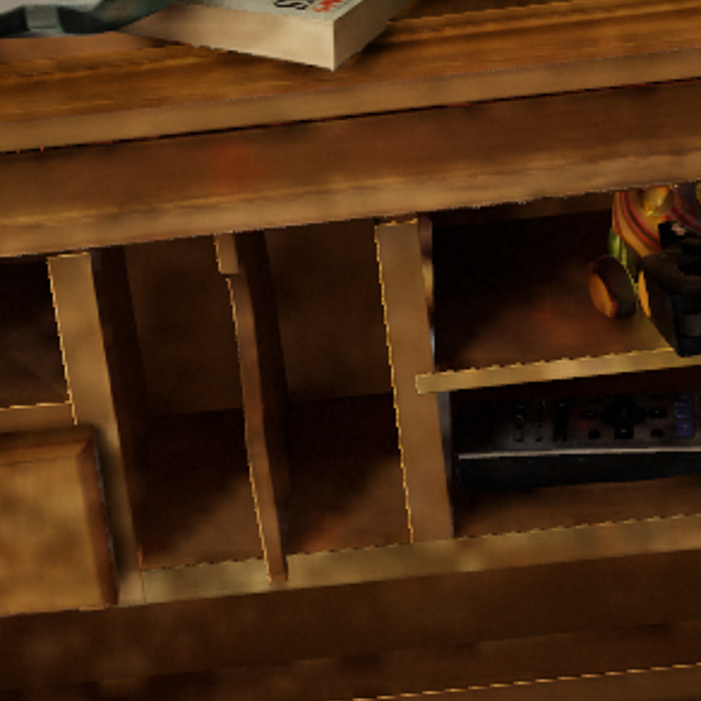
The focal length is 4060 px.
how far apart the point at (397,306) and the wooden furniture at (303,157)
Answer in m. A rough figure will do.
A straight line from the point at (397,306) to the wooden furniture at (303,157) would be 0.1 metres long.
Next, the distance between the point at (202,169) and the point at (286,675). Answer in m. A rough figure will do.
Going straight from the point at (202,169) to the point at (286,675) covers 0.4 metres.
The wooden furniture at (303,157) is how far from the camera in m? A rough figure will do.
From where the picture was taken, the wooden furniture at (303,157) is about 1.6 metres away.
For the log: distance between the point at (589,66) and the point at (428,596) in m? A rough figure will do.
The actual distance between the point at (589,66) and the point at (428,596) is close to 0.4 metres.
Tell me the distance between the camera and the point at (286,675). Answer in m. A rough figure will do.
In camera coordinates, the point at (286,675) has a depth of 2.0 metres.
The point at (397,306) is how far from the camera in m? A rough figure will do.
The camera sees the point at (397,306) at a depth of 1.7 metres.
